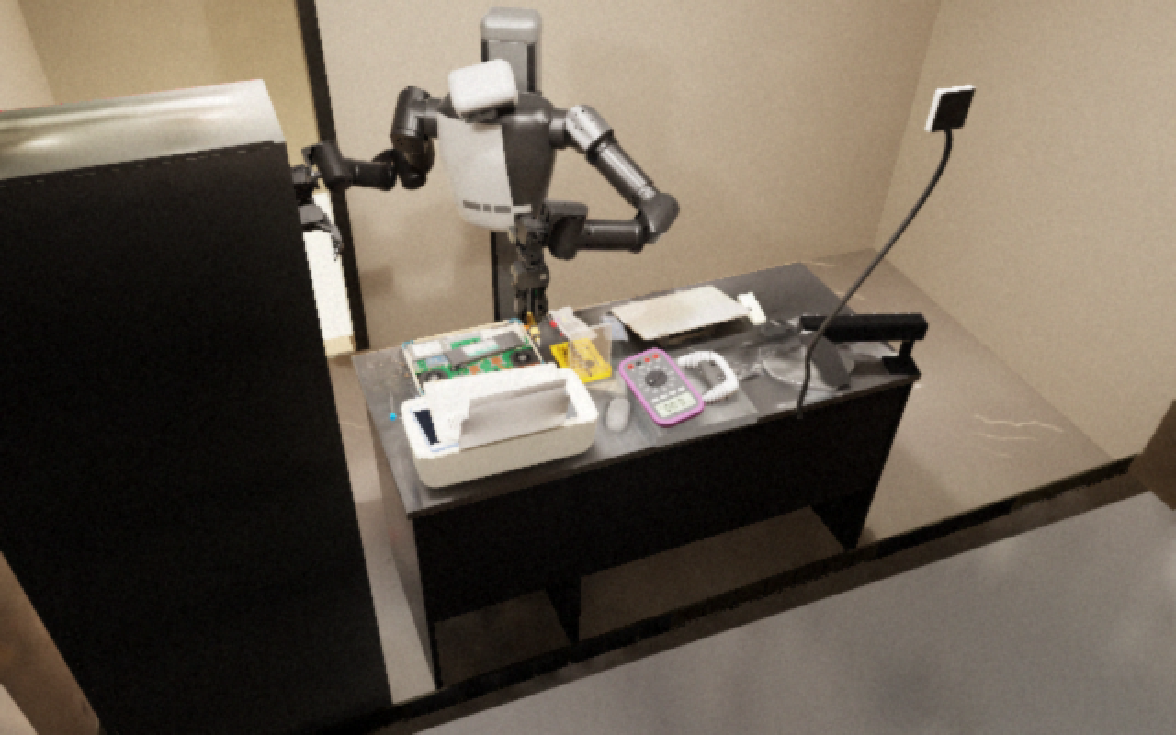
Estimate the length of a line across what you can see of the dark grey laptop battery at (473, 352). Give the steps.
Real size ≈ 21.3 cm
Endpoints: (448, 361), (521, 338)
Size in the image = √((521 - 448)² + (361 - 338)²) = 77 px
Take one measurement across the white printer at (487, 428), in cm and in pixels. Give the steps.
Real size ≈ 43.3 cm
Endpoints: (409, 446), (594, 405)
Size in the image = √((594 - 409)² + (446 - 405)²) = 189 px
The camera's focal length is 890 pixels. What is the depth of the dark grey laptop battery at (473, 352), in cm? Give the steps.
Distance = focal length · real size / size in the image = 890 · 21.3 / 77 = 246.2 cm
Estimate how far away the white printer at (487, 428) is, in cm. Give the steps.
Distance = focal length · real size / size in the image = 890 · 43.3 / 189 = 203.9 cm
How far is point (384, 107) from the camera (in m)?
3.039
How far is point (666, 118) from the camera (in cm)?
346.9
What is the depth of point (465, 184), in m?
2.326
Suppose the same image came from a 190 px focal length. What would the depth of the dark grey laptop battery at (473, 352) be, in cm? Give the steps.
Distance = focal length · real size / size in the image = 190 · 21.3 / 77 = 52.6 cm
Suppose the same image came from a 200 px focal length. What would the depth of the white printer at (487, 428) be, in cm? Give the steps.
Distance = focal length · real size / size in the image = 200 · 43.3 / 189 = 45.8 cm
